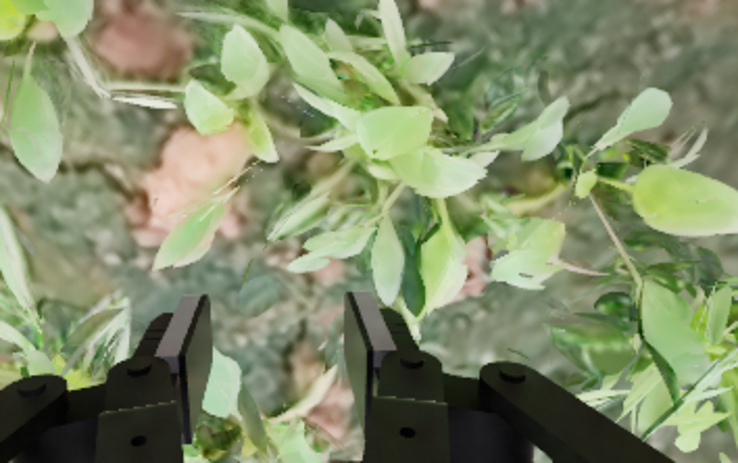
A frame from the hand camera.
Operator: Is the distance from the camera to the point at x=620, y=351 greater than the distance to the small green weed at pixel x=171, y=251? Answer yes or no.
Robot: yes
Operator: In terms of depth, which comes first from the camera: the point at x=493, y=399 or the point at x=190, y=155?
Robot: the point at x=493, y=399
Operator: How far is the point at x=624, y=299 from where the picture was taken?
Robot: 8.1 inches
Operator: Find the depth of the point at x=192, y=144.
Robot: 6.8 inches
